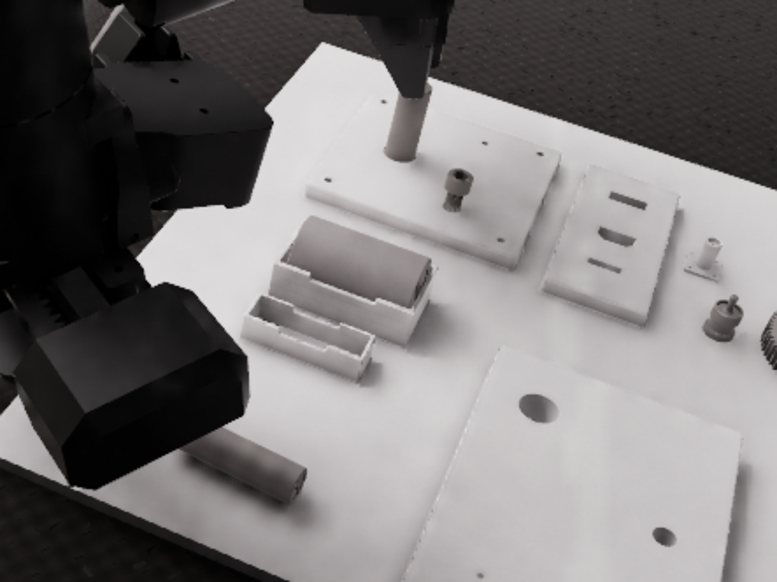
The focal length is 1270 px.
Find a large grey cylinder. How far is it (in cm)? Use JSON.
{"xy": [390, 263], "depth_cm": 55.3}
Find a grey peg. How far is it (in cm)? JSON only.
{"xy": [407, 130], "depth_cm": 65.0}
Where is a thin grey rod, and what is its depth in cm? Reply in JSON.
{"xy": [248, 458], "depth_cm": 47.7}
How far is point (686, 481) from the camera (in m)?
0.501
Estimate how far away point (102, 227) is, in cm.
40.5
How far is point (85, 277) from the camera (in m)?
0.401
